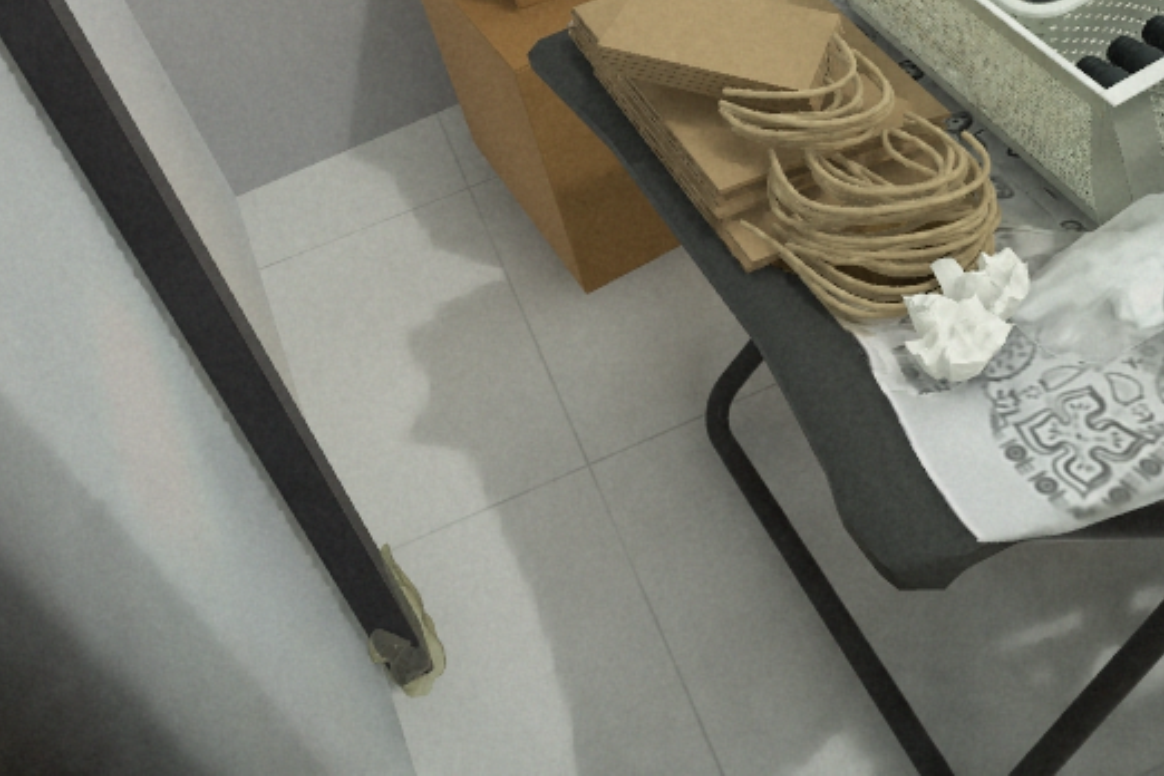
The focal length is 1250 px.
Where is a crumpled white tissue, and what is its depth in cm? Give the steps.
Pixel: (962, 353)
Edge pixels: (958, 303), (958, 381)
Size in pixels = 381 - 303 = 78 px
Physical size ≈ 3.6 cm
Distance from the camera = focal length · physical size / size in pixels = 1250 · 3.6 / 78 = 57.7 cm
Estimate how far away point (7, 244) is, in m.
0.530
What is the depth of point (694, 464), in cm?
106.7
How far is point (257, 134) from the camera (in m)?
1.409
